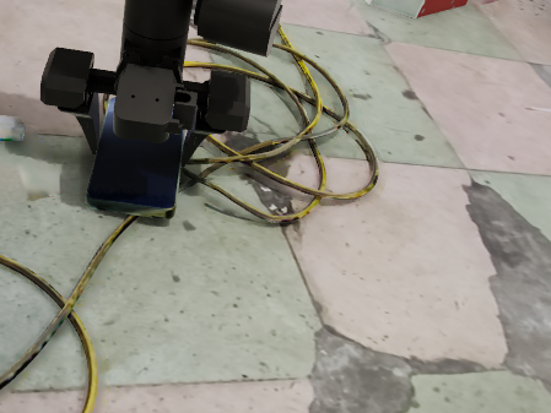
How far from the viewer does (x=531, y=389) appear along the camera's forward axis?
2.557 feet

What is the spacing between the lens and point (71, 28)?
97.7 cm

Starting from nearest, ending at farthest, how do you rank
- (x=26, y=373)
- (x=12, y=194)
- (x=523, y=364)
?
(x=26, y=373) < (x=12, y=194) < (x=523, y=364)

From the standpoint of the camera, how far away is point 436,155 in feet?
3.423

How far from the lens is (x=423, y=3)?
1324 mm

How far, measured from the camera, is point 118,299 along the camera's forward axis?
0.691 meters

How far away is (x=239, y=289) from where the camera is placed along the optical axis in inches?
29.43

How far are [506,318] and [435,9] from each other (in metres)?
0.686

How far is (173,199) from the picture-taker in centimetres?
76.9

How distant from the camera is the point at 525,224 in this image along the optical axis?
0.991 m

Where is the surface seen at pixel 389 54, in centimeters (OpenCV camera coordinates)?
(16.7, -22.2, 121.4)

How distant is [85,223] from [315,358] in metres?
0.235

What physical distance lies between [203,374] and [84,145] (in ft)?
0.932

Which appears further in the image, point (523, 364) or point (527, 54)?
point (527, 54)

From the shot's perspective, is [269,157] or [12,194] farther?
[269,157]

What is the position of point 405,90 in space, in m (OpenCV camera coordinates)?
(0.179, -0.161, 1.147)

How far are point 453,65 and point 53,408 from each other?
86.5 centimetres
